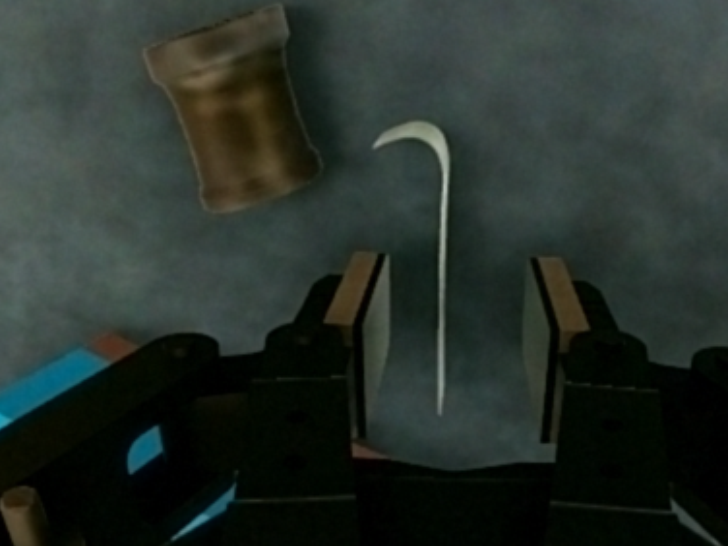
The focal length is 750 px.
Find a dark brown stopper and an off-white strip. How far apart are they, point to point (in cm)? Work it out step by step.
Dark brown stopper: at (233, 124), depth ≈ 13.3 cm
Off-white strip: at (426, 132), depth ≈ 15.0 cm
Gap in the image plane ≈ 3.5 cm
Depth gap = 15.0 - 13.3 = 1.7 cm
Total distance = √(gap in the image plane² + depth gap²) = √(3.5² + 1.7²) = 3.9 cm
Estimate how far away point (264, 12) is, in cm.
13.0
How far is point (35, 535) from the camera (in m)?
0.070
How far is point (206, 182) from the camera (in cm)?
14.0
